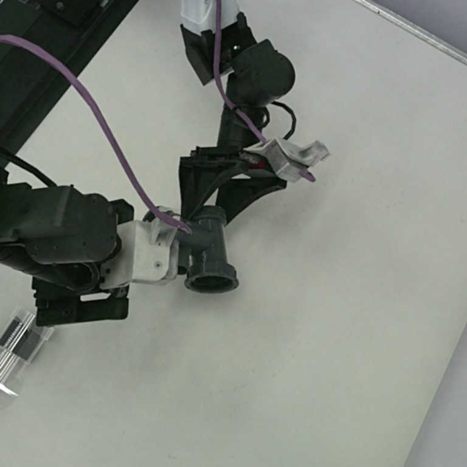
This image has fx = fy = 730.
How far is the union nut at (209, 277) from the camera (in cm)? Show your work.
True size ~ 6.3 cm
Edges: (186, 277), (236, 277)
Apparent size = 236 - 186 = 50 px
Distance from the camera = focal length * true size / apparent size = 730 * 6.3 / 50 = 92.0 cm
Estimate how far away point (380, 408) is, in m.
1.02
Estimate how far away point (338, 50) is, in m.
1.23
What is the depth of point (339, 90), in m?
1.20
